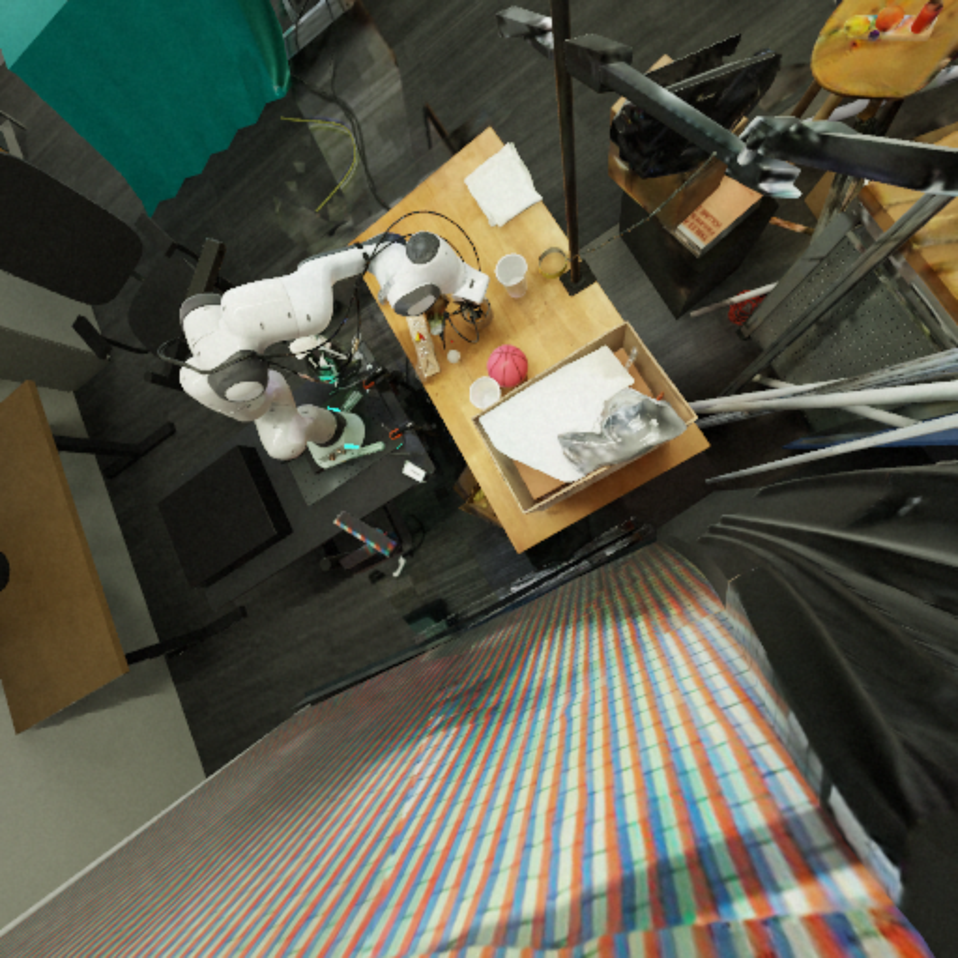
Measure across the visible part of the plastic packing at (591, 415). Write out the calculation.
Actual span ≈ 34.1 cm
Edge pixels: (511, 456), (649, 387)
Span in the image = √((649 − 511)² + (456 − 387)²) = 154 px
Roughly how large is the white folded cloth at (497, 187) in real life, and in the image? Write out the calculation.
Actual span ≈ 16.9 cm
Edge pixels: (477, 200), (527, 170)
Span in the image = √((527 − 477)² + (200 − 170)²) = 58 px
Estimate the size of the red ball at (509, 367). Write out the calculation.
Actual span ≈ 10.8 cm
Edge pixels: (493, 351), (521, 379)
Span in the image = √((521 − 493)² + (379 − 351)²) = 40 px
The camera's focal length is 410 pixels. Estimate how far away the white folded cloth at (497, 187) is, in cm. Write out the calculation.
Distance = focal length × actual span ÷ span in the image = 410 × 16.9 ÷ 58 = 119.5 cm
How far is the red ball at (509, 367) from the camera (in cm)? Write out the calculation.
Distance = focal length × actual span ÷ span in the image = 410 × 10.8 ÷ 40 = 110.7 cm
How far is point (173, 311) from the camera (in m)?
2.072
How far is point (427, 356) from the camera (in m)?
1.281
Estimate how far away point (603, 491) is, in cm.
113.7
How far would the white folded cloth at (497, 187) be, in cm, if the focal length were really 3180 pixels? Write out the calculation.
Distance = focal length × actual span ÷ span in the image = 3180 × 16.9 ÷ 58 = 926.6 cm
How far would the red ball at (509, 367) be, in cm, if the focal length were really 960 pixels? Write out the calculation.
Distance = focal length × actual span ÷ span in the image = 960 × 10.8 ÷ 40 = 259.2 cm
